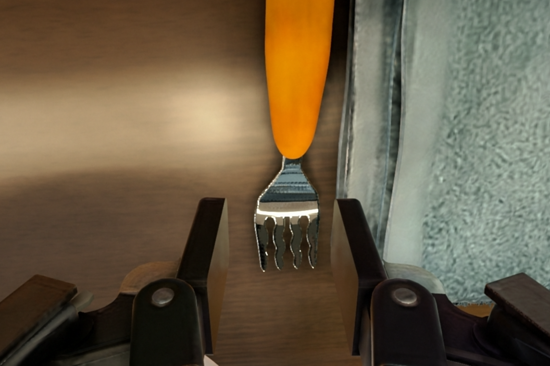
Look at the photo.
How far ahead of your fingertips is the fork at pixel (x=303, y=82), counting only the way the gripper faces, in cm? 3.8
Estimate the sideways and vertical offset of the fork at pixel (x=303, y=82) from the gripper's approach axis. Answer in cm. right 0.8, up 3.0
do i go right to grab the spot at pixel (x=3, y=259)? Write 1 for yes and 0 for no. 0
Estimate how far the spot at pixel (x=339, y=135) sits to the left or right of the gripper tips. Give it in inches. right 0.9
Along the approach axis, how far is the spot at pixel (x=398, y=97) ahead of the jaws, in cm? 3.7
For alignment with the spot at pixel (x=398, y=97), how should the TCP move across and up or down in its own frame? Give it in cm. right 3.9, up 2.5
